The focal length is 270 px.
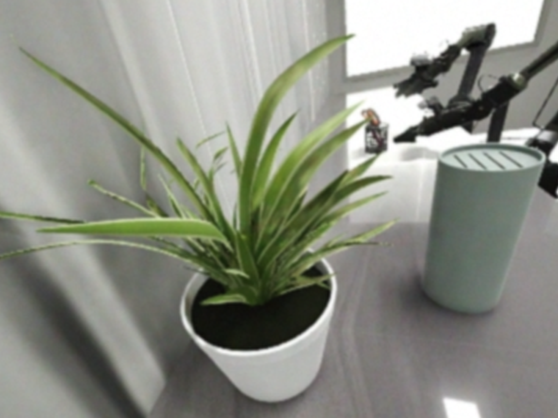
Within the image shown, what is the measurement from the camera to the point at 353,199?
780 millimetres

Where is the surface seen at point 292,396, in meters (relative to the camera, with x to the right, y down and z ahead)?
(0.015, 0.235, 0.329)

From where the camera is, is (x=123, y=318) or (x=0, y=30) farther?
(x=123, y=318)

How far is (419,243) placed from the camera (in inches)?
22.49

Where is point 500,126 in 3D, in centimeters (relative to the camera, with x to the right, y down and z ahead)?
(76.3, -28.4, 104.1)

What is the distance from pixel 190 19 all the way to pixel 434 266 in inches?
23.25

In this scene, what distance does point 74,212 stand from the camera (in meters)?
0.260

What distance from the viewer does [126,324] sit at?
0.312 meters

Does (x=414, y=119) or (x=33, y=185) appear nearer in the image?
(x=33, y=185)

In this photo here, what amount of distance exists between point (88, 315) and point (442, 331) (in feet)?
1.478

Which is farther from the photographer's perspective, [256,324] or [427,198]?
[427,198]

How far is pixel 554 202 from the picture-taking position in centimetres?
63.4

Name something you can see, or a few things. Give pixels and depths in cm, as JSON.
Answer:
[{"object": "knife block", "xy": [464, 218], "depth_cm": 35.5}, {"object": "spider plant", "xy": [267, 334], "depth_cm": 28.4}, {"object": "black mesh bin", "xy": [373, 151], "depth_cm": 110.0}]

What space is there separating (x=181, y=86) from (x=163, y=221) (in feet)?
1.227

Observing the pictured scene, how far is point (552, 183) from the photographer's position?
0.814 metres

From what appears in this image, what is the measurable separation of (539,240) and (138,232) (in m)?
0.675

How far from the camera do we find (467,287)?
15.49 inches

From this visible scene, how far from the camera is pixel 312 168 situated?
258 millimetres
